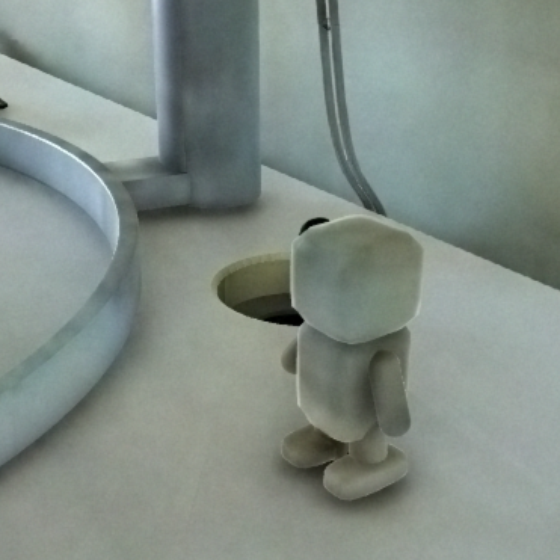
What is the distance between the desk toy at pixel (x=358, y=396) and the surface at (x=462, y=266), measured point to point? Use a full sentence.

As the crow flies, the desk toy at pixel (x=358, y=396) to the surface at (x=462, y=266) is 17.1 cm.

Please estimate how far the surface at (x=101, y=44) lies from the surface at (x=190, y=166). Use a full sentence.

The surface at (x=101, y=44) and the surface at (x=190, y=166) are 26.4 cm apart.

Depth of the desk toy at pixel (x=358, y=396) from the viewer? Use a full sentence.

From the viewpoint of this photo, the desk toy at pixel (x=358, y=396) is 27.6 cm away.

